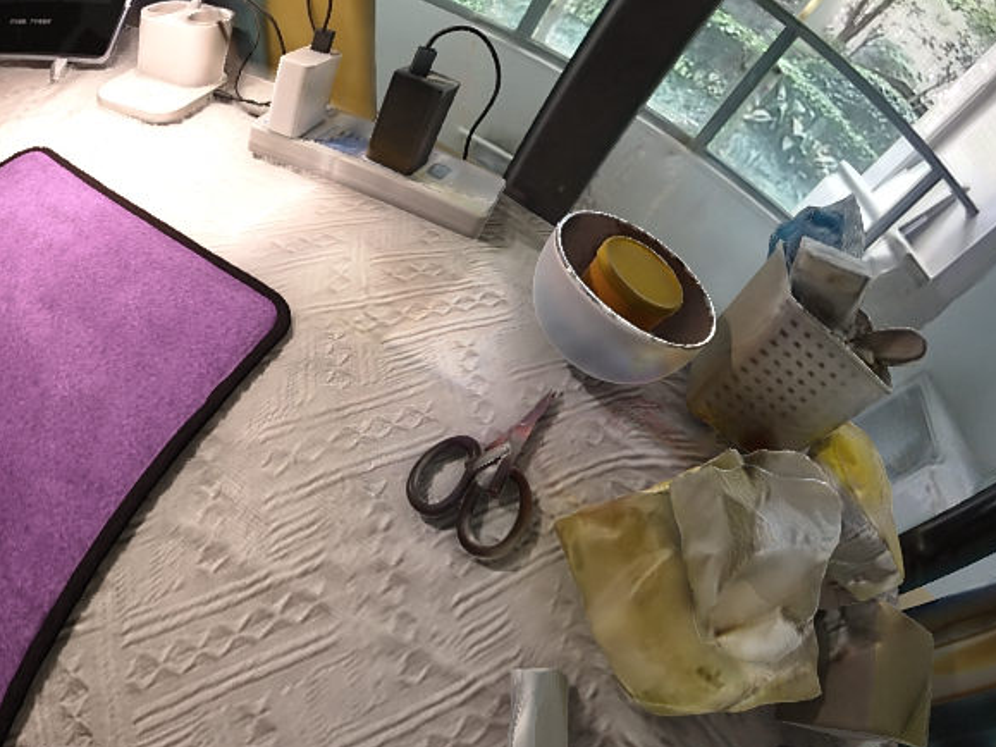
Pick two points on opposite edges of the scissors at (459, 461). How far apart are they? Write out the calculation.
Real size ≈ 5.2 cm
Endpoints: (422, 454), (524, 475)
Size in the image = √((524 - 422)² + (475 - 454)²) = 104 px
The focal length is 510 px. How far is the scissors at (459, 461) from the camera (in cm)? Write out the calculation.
Distance = focal length × real size / size in the image = 510 × 5.2 / 104 = 25.5 cm
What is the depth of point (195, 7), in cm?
23.3
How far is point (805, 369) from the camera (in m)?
0.279
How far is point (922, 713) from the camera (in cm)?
20.7
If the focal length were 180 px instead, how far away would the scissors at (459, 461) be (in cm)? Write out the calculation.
Distance = focal length × real size / size in the image = 180 × 5.2 / 104 = 9.0 cm
